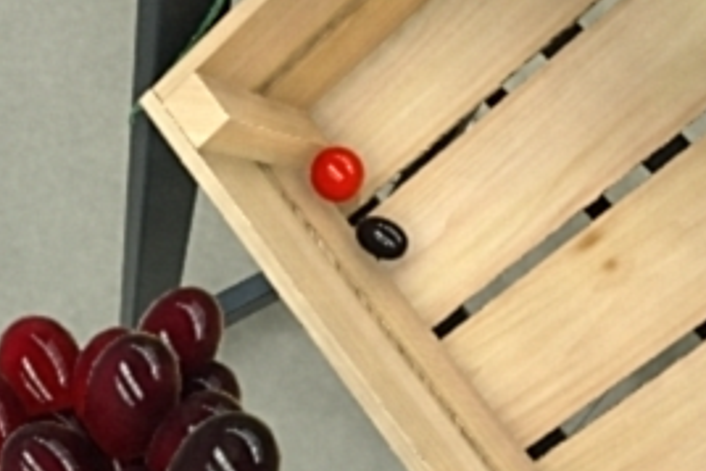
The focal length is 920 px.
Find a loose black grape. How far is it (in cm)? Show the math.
Location: (370, 238)
Opposite edges: (355, 238), (407, 238)
Size in pixels = 407 - 355 = 52 px
True size ≈ 2.6 cm
Distance = focal length * true size / size in pixels = 920 * 2.6 / 52 = 46.0 cm
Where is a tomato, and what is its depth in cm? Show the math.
Location: (330, 167)
Opposite edges: (317, 155), (356, 194)
Size in pixels = sqrt((356 - 317)^2 + (194 - 155)^2) = 55 px
True size ≈ 2.9 cm
Distance = focal length * true size / size in pixels = 920 * 2.9 / 55 = 48.5 cm
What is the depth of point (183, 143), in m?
0.386
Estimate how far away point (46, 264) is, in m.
0.792
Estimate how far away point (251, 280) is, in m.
0.769
